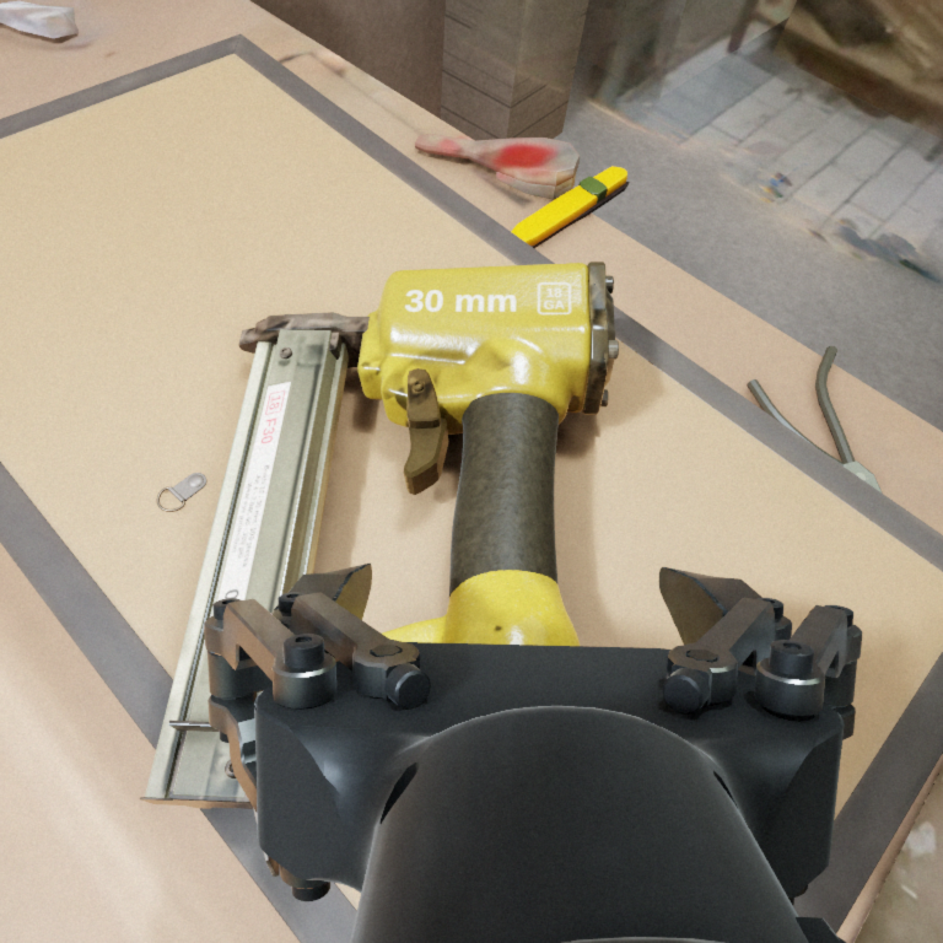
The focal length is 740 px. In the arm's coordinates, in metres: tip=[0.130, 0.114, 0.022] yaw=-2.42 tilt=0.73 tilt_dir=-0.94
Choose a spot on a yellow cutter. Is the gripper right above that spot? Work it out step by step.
Yellow cutter: pixel (566, 213)
Spot straight below the gripper: (506, 597)
Offset right in the image: about 0.064 m
Offset up in the image: about 0.368 m
Image right, in the arm's axes = (cos(yaw), sin(yaw)) = (cos(-2.42), sin(-2.42)) = (-0.751, -0.661)
Image up, in the arm's axes = (-sin(yaw), cos(yaw)) = (0.661, -0.751)
Move = offset right * image right + offset up * image up = 0.064 * (-0.751, -0.661) + 0.368 * (0.661, -0.751) = (0.195, -0.319) m
New position = tip + move = (0.130, 0.114) + (0.195, -0.319) = (0.325, -0.205) m
Distance to move = sqrt(0.195^2 + (-0.319)^2) = 0.374 m
Lined up (within 0.02 m)? 0.374 >= 0.02, so no
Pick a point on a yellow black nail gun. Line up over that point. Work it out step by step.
Yellow black nail gun: pixel (527, 333)
Spot straight below the gripper: (506, 597)
Offset right in the image: about 0.009 m
Offset up in the image: about 0.116 m
Image right, in the arm's axes = (cos(yaw), sin(yaw)) = (cos(-2.42), sin(-2.42)) = (-0.751, -0.661)
Image up, in the arm's axes = (-sin(yaw), cos(yaw)) = (0.661, -0.751)
Move = offset right * image right + offset up * image up = 0.009 * (-0.751, -0.661) + 0.116 * (0.661, -0.751) = (0.070, -0.093) m
New position = tip + move = (0.130, 0.114) + (0.070, -0.093) = (0.200, 0.021) m
Distance to move = sqrt(0.070^2 + (-0.093)^2) = 0.116 m
Already lined up (within 0.02 m)? 0.116 >= 0.02, so no
